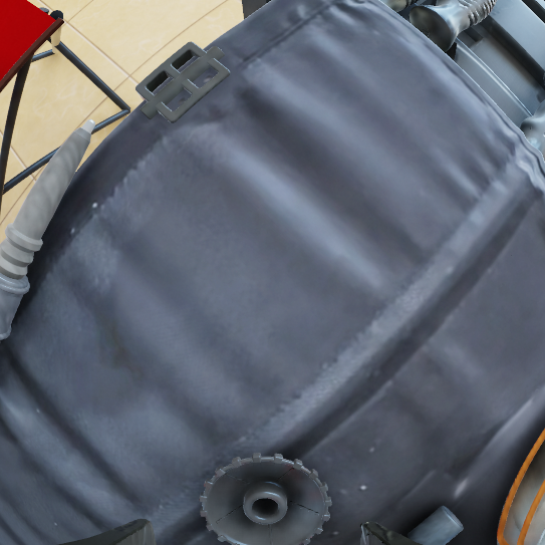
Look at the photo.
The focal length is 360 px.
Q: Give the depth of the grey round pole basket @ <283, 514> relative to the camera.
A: 12.2 centimetres
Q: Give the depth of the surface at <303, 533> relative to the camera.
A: 12.4 centimetres
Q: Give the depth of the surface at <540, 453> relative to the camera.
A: 12.6 centimetres
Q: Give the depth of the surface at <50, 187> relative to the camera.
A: 11.8 centimetres
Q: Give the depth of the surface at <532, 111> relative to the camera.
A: 22.7 centimetres
